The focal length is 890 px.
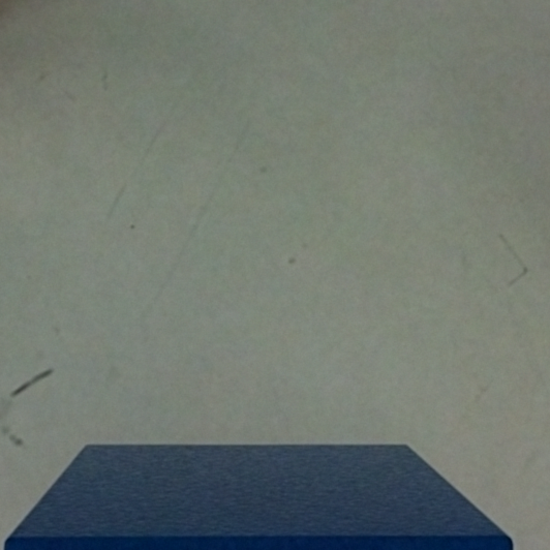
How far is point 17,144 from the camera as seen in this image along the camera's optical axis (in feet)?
0.906

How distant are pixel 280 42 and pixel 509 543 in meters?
0.215

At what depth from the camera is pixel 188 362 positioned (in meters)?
0.281

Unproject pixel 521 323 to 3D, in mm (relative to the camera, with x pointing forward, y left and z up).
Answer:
(286, -77, -15)

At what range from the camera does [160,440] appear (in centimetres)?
28.1

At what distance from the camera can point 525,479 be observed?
288 millimetres

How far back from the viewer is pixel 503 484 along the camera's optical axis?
0.288 metres

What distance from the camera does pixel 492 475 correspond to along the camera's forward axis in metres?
0.287

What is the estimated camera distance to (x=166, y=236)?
280 mm

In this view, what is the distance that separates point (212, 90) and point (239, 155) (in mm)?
22

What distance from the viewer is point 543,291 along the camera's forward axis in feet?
0.940

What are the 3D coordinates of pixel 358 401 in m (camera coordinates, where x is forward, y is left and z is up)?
(0.284, -0.026, -0.040)

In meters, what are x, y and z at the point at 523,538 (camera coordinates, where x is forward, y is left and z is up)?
(0.289, -0.078, -0.082)

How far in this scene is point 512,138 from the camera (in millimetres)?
284

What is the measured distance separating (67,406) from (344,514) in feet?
0.643
